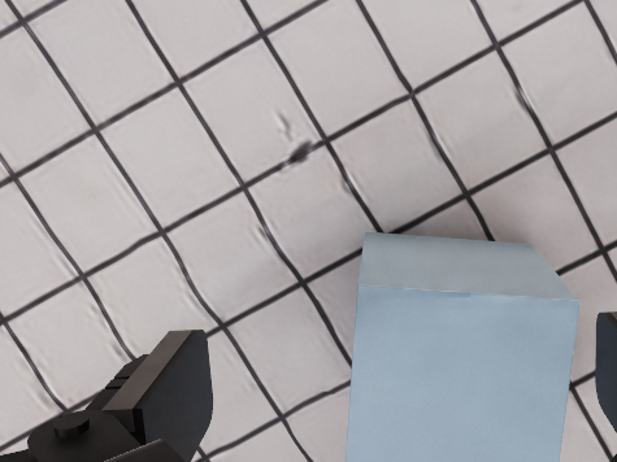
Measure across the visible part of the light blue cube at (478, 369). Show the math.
True size: about 6.9 cm
Endpoints: (352, 360), (570, 376)
Size in pixels = sqrt((570 - 352)^2 + (376 - 360)^2) = 219 px
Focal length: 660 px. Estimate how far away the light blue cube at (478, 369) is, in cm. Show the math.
Distance = focal length * true size / size in pixels = 660 * 6.9 / 219 = 20.8 cm
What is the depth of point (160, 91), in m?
0.259
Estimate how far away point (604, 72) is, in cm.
26.0
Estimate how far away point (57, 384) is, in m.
0.277
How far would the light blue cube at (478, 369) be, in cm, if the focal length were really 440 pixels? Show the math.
Distance = focal length * true size / size in pixels = 440 * 6.9 / 219 = 13.9 cm
